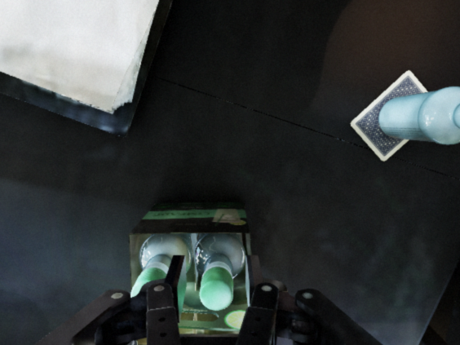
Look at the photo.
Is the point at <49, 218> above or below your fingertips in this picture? above
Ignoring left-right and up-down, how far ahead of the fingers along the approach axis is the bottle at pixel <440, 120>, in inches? 3.6 inches
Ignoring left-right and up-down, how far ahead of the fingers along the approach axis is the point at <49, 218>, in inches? 7.8 inches
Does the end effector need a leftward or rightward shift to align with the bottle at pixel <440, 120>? right
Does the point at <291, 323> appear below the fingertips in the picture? yes
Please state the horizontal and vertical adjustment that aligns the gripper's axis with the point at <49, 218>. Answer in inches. left: 8.4 inches, down: 1.4 inches
